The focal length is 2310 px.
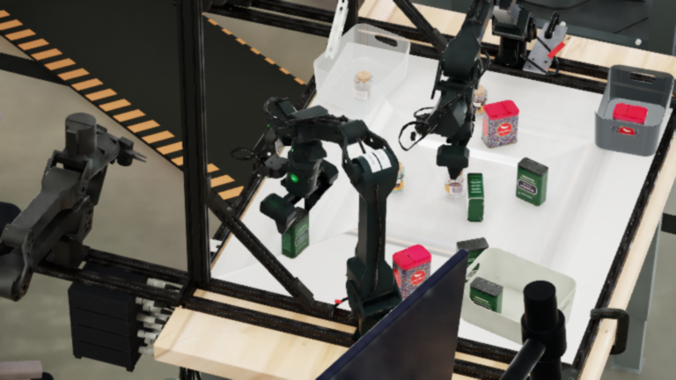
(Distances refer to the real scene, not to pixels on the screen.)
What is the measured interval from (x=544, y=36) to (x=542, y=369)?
5.035ft

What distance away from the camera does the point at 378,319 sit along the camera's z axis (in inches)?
163.63

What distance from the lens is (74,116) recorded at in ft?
14.05

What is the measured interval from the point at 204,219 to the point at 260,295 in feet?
0.62

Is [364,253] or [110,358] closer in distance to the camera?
[364,253]

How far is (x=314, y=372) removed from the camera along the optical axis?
4.17 meters

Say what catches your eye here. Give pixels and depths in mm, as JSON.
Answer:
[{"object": "clear plastic bin", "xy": [340, 57], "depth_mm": 4854}, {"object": "grey plastic bin", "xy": [662, 87], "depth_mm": 4765}, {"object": "red lidded tin", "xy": [503, 117], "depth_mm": 4633}, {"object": "spice tin", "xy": [532, 181], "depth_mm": 4501}]

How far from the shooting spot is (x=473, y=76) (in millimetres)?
4349

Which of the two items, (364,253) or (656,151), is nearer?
(364,253)

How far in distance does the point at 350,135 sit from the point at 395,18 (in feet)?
3.49

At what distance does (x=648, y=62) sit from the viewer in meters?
4.92

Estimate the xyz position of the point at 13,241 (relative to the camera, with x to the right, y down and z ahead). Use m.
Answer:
(-0.576, 0.092, 4.111)

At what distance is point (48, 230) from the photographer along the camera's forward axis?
4.22m

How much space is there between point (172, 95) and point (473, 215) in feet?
6.16

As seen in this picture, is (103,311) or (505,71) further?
(505,71)

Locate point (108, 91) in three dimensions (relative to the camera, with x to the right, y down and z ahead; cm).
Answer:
(-61.6, -26.3, 621.1)

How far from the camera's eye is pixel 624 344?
14.063 feet

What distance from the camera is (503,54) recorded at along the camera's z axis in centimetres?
485.3
